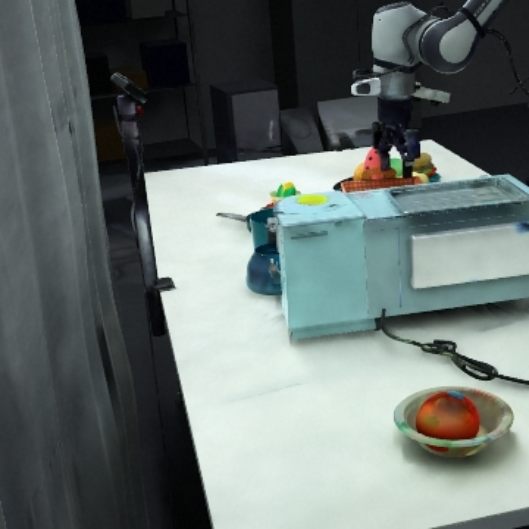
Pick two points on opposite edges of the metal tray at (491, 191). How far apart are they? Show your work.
True span ≈ 22.8 cm
Edge pixels: (391, 202), (520, 189)
Span in pixels = sqrt((520 - 391)^2 + (202 - 189)^2) = 130 px
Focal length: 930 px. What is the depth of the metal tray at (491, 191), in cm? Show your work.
Distance = focal length * true span / span in pixels = 930 * 22.8 / 130 = 163.1 cm
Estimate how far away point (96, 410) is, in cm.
170.5
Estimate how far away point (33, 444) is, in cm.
138.4
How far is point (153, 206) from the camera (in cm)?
238.1
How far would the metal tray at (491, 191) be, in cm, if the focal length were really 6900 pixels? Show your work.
Distance = focal length * true span / span in pixels = 6900 * 22.8 / 130 = 1210.2 cm
